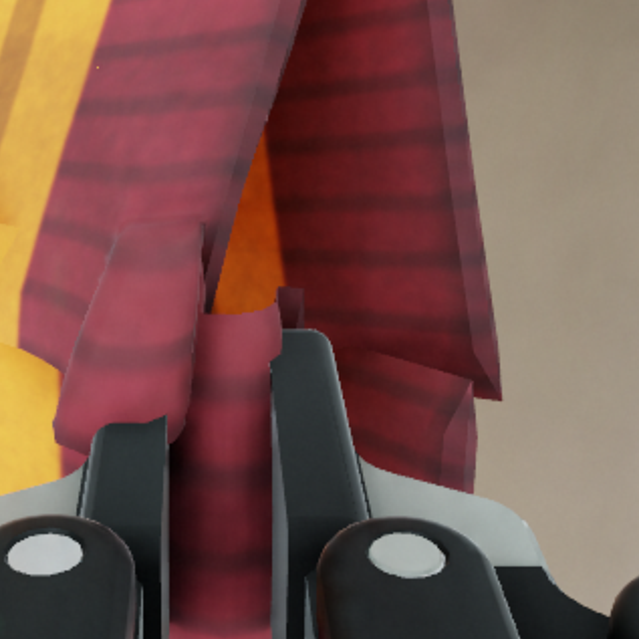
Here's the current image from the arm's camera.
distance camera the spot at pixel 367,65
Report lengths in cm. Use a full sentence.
Seen from the camera, the spot at pixel 367,65 lies at a depth of 15.6cm.
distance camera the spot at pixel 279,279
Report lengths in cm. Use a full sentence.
Seen from the camera, the spot at pixel 279,279 lies at a depth of 17.7cm.
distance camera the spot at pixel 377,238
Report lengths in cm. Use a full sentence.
Seen from the camera, the spot at pixel 377,238 lies at a depth of 16.1cm.
